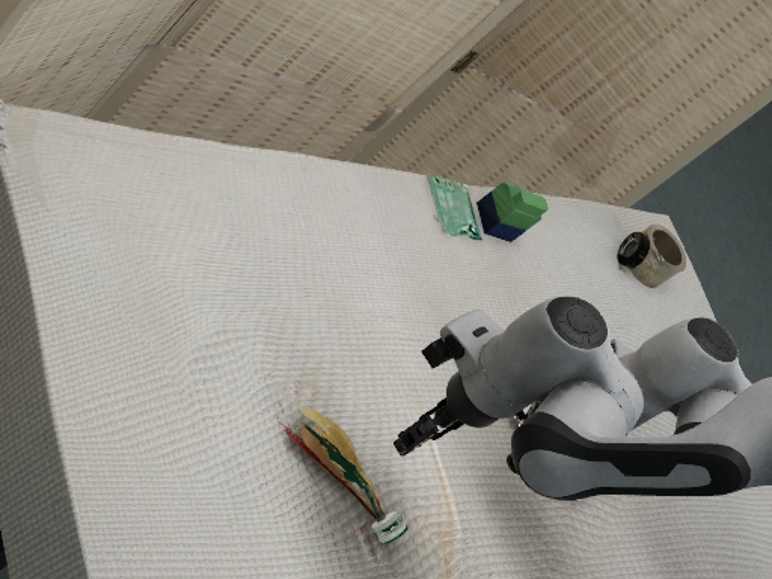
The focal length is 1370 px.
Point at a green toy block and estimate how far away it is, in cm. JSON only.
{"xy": [522, 205], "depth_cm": 221.1}
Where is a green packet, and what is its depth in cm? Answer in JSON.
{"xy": [457, 210], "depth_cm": 223.4}
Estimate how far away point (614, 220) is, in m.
2.549
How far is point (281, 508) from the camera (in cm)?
168.6
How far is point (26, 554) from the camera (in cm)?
155.6
